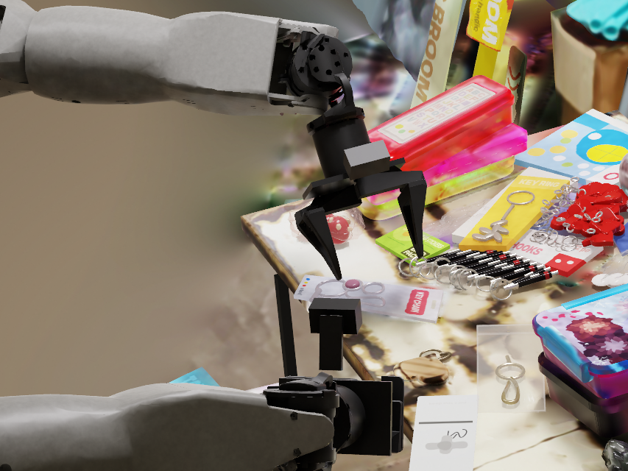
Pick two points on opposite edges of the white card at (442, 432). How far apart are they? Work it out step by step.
Physical span ≈ 6.3 cm
Edges: (413, 430), (475, 435)
Span in pixels = √((475 − 413)² + (435 − 430)²) = 62 px
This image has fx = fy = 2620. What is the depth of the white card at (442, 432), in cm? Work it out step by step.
Distance from the camera = focal length × physical span / span in pixels = 2620 × 6.3 / 62 = 266.2 cm
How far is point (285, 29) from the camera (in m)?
2.767
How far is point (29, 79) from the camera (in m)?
2.830
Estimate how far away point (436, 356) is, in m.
2.705
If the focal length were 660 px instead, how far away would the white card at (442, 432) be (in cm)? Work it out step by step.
Distance from the camera = focal length × physical span / span in pixels = 660 × 6.3 / 62 = 67.1 cm
